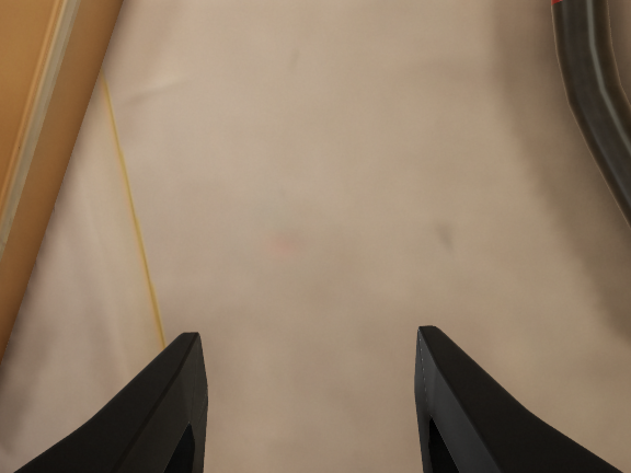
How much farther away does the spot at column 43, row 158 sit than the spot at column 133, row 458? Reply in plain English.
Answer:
16.3 cm.
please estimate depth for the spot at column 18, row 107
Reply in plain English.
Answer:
Depth: 23.7 cm.
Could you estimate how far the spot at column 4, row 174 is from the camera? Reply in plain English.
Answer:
Looks like 24.7 cm.
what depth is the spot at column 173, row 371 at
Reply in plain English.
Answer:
That's 9.6 cm.
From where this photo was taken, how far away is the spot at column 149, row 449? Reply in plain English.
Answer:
It's 8.3 cm away.
